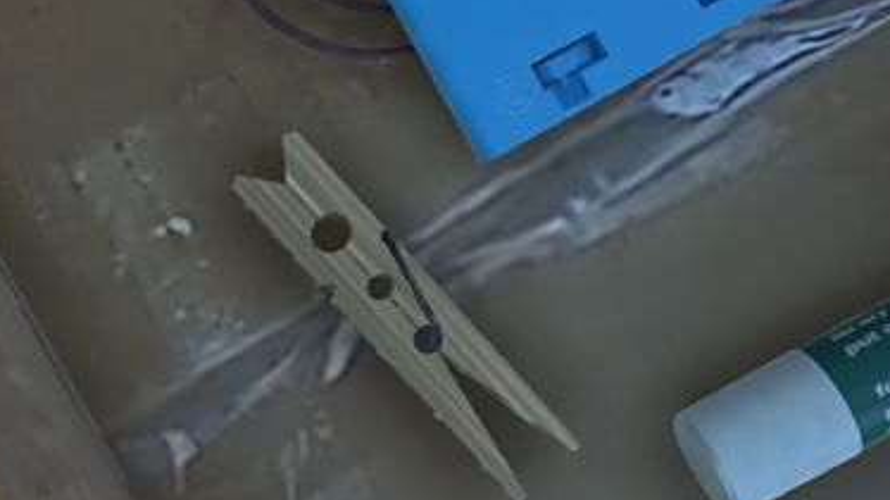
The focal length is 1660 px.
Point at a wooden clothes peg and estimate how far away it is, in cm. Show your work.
Pixel: (417, 294)
Edges: (371, 345), (437, 285)
Size in pixels = √((437 − 371)² + (345 − 285)²) = 89 px
True size ≈ 1.3 cm
Distance from the camera = focal length × true size ÷ size in pixels = 1660 × 1.3 ÷ 89 = 24.2 cm
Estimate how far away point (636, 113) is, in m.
0.25
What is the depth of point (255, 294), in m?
0.25
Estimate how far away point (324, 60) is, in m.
0.25
